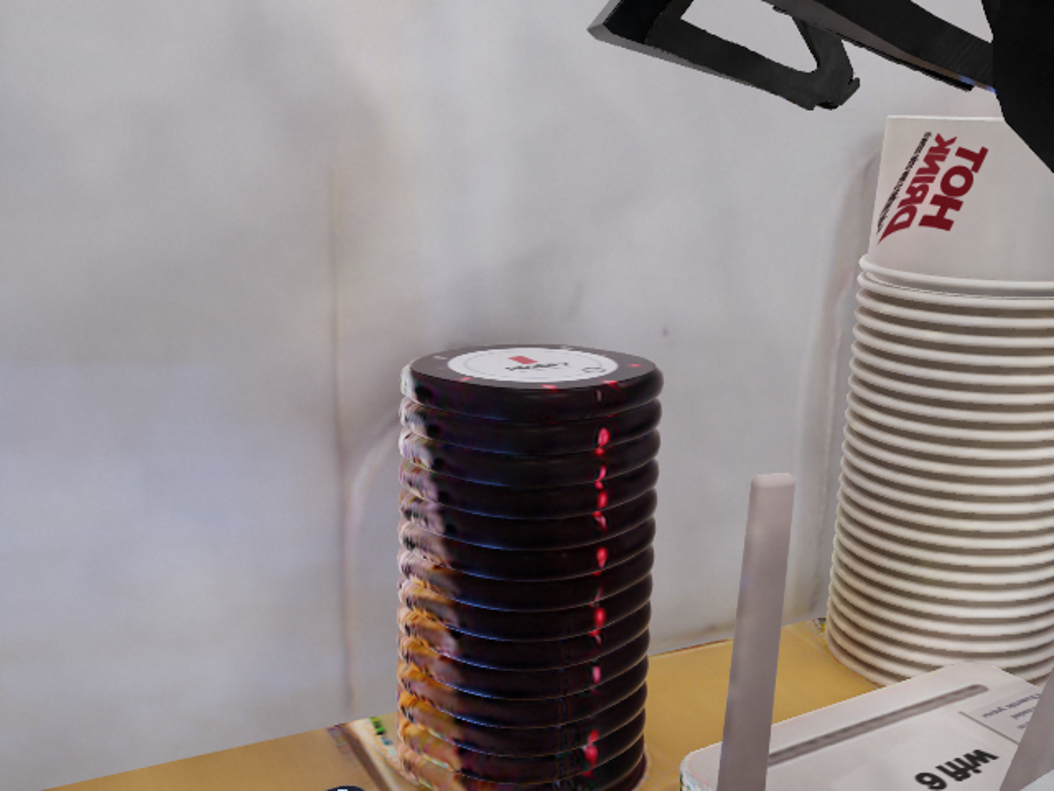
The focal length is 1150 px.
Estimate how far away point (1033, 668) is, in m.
0.588
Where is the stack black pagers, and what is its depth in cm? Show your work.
Location: (577, 393)
Edges: (400, 383), (663, 383)
Span in pixels = 663 - 400 = 263 px
True span ~ 10.7 cm
Distance from the camera = focal length * true span / span in pixels = 1150 * 10.7 / 263 = 46.8 cm
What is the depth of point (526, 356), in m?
0.499
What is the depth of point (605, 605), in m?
0.474
